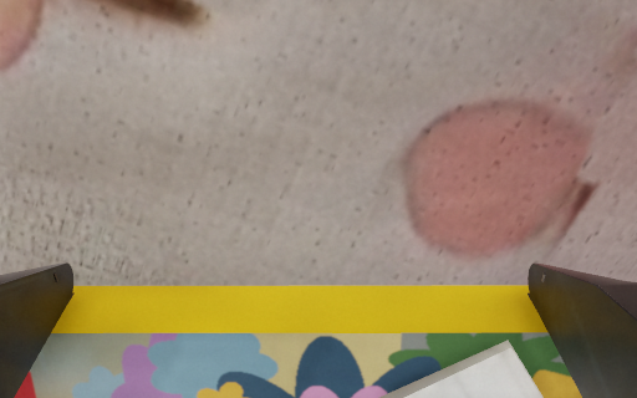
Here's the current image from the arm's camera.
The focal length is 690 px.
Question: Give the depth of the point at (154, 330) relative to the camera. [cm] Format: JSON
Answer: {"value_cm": 13}

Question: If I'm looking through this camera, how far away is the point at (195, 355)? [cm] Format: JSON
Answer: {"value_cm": 14}

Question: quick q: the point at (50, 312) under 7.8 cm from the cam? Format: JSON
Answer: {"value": false}

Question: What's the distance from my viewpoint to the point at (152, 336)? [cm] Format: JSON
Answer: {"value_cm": 13}

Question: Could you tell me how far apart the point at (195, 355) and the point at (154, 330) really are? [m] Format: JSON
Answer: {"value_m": 0.01}

